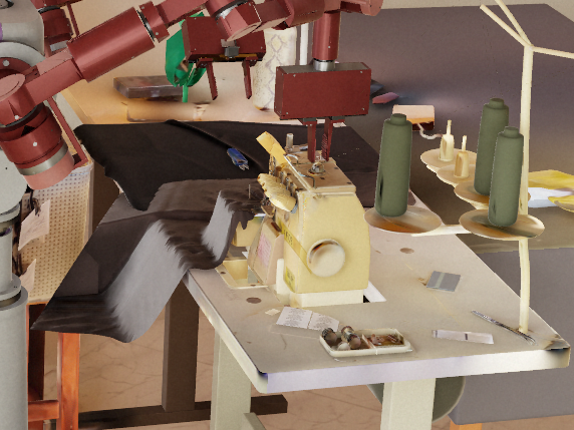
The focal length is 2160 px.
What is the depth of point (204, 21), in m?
4.398
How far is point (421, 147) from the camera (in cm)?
464.4
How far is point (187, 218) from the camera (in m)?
4.069
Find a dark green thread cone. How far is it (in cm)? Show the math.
Position in the image: (511, 185)
Edges: (501, 226), (511, 126)
Size in the image = √((511 − 501)² + (226 − 126)²) = 100 px
Physical size ≈ 16.9 cm
Distance from the camera = focal length × physical size ÷ size in the image = 2160 × 16.9 ÷ 100 = 365.0 cm
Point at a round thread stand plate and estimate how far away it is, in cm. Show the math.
Position in the image: (416, 219)
Edges: (364, 220), (441, 220)
Size in the image = 441 − 364 = 77 px
Physical size ≈ 12.8 cm
Distance from the camera = focal length × physical size ÷ size in the image = 2160 × 12.8 ÷ 77 = 359.1 cm
